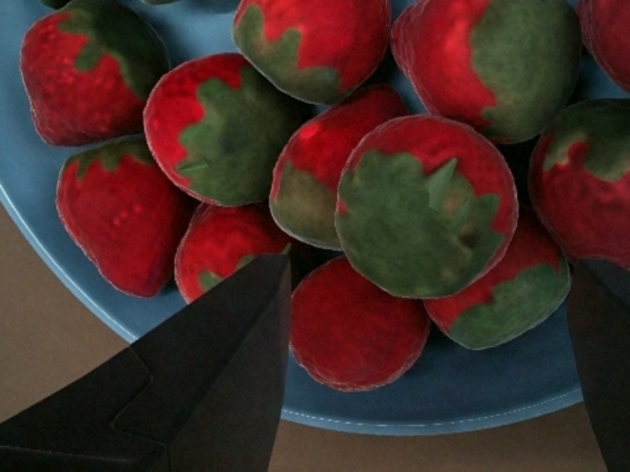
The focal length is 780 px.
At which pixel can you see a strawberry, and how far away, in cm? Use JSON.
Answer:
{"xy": [423, 171], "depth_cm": 12.3}

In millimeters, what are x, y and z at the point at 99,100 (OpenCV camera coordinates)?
(-47, -30, 172)

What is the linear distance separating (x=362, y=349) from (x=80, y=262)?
0.08 m

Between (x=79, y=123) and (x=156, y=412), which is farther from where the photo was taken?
(x=79, y=123)

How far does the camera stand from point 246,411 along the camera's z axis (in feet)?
0.27

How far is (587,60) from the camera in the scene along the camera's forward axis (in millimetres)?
156

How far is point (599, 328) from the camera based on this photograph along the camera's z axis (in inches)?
3.75

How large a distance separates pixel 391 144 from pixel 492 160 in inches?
0.66

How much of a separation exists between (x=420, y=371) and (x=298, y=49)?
7.7 centimetres

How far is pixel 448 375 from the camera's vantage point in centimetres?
17.1

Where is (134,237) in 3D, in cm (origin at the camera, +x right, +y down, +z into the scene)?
(-4.0, 0.0, 17.5)

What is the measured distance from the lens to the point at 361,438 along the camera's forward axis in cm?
21.1

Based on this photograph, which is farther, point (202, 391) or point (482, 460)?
point (482, 460)

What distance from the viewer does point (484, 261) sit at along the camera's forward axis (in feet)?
0.42

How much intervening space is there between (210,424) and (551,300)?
0.10 meters

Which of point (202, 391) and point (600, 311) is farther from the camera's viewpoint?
point (600, 311)

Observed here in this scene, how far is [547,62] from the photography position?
0.435 feet

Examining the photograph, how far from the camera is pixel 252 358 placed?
0.08 m
